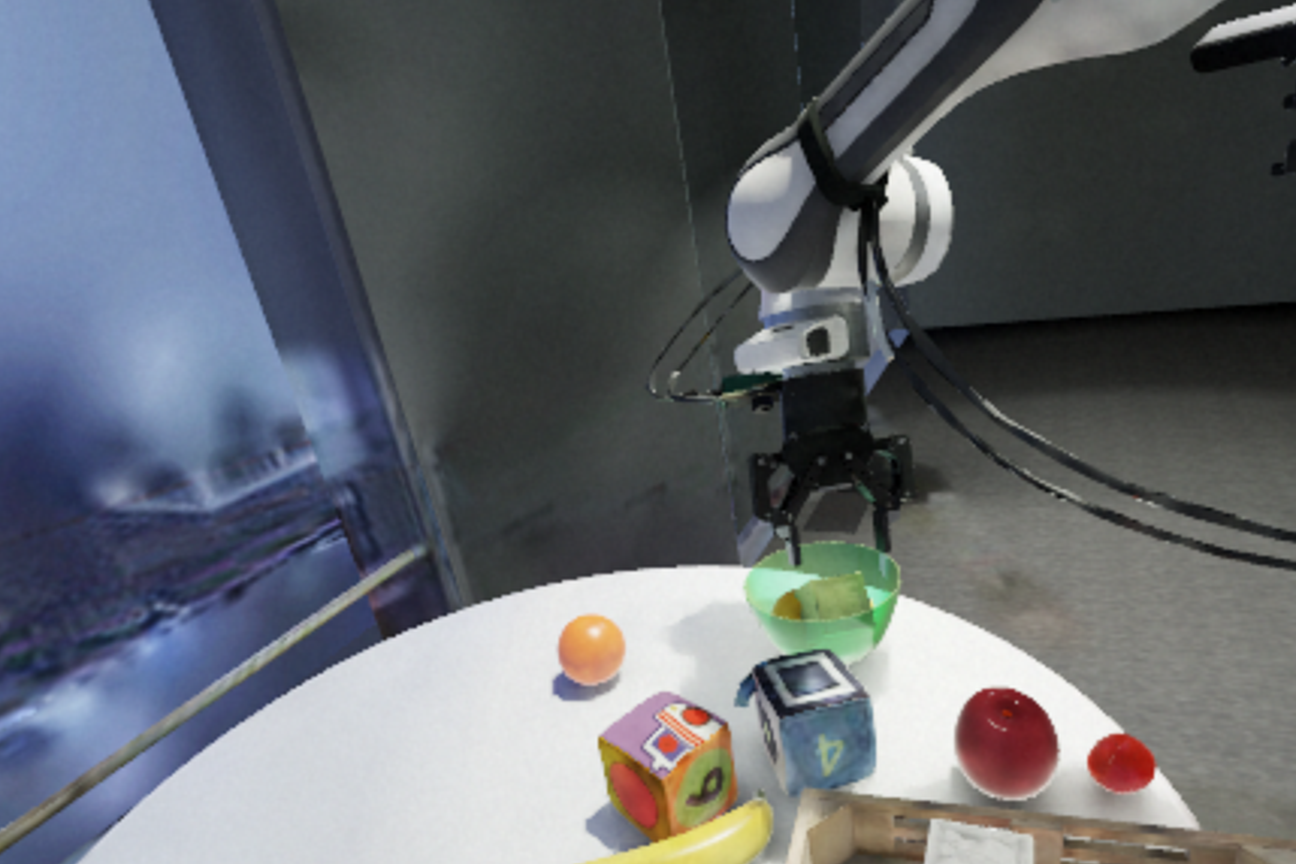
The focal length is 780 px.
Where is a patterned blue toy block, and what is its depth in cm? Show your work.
Position in the image: (814, 720)
Edges: (776, 656), (848, 781)
Apparent span = sqrt((848 - 776)**2 + (781 - 656)**2) = 144 px
Actual span ~ 11.3 cm
Distance = focal length * actual span / apparent span = 780 * 11.3 / 144 = 61.2 cm
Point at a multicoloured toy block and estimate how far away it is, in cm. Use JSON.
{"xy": [644, 756], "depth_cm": 57.6}
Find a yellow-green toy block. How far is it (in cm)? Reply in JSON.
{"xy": [826, 590], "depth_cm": 72.8}
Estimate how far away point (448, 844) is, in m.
0.638
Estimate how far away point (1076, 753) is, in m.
0.614
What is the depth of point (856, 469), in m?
0.676
